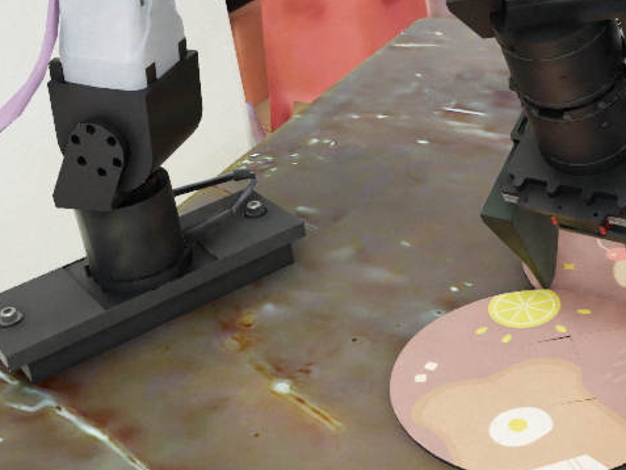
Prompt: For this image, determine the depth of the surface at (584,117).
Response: 0.528 meters

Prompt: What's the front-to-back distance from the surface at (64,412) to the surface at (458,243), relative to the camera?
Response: 0.099 meters

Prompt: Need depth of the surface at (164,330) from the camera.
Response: 0.683 meters

